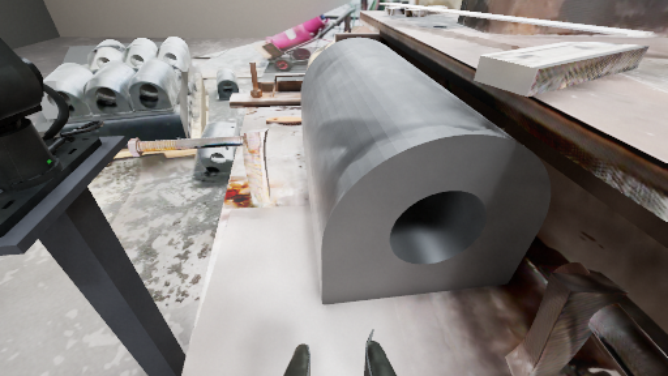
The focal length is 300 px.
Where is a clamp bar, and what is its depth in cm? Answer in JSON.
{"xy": [275, 99], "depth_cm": 60.1}
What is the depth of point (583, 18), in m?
0.330
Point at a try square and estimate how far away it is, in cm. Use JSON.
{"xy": [570, 67], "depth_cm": 16.5}
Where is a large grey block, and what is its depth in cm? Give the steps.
Position in the image: (433, 219)
Edges: (415, 66), (441, 290)
Size in pixels = sqrt((441 - 415)^2 + (290 - 66)^2) = 226 px
True size: about 20.3 cm
Depth = focal length * true size / size in pixels = 300 * 20.3 / 226 = 26.9 cm
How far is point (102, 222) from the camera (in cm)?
42.1
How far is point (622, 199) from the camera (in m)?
0.346
